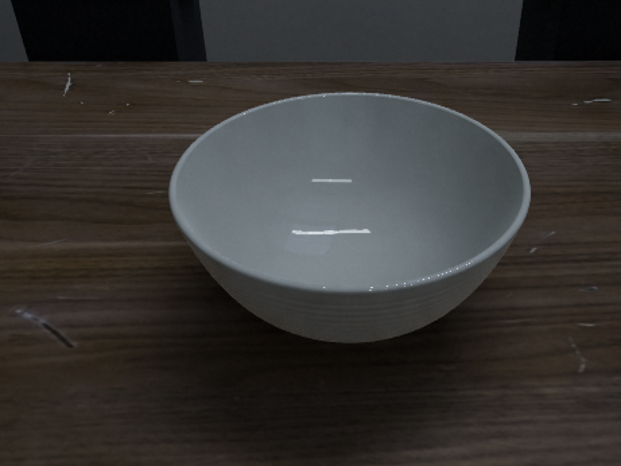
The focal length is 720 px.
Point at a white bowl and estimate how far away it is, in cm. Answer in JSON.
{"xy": [367, 241], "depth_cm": 33.8}
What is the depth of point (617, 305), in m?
0.322
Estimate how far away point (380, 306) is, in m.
0.237
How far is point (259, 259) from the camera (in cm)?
31.6
